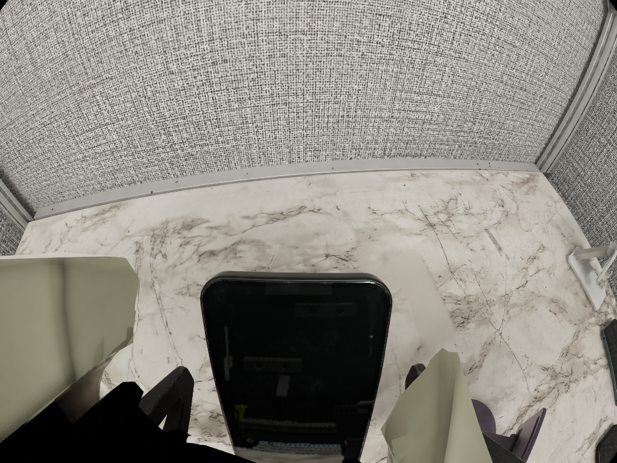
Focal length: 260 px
Prompt: Could you tell me the side and height adjustment to line the gripper up with the spot at (x=211, y=147)? Tell me briefly.
Response: Jog 14.0 centimeters left and 6.0 centimeters up.

Prompt: Operator question: is the spot at (x=150, y=274) on the right of the gripper? (Y/N)
Response: N

Prompt: How far off are the gripper fingertips from the spot at (x=130, y=207)? Tell me briefly.
Response: It measures 35.8 centimeters.

Prompt: Going 9 centimeters along the direction the fingers point: short of the spot at (x=150, y=274) still? (Y/N)
Response: Y

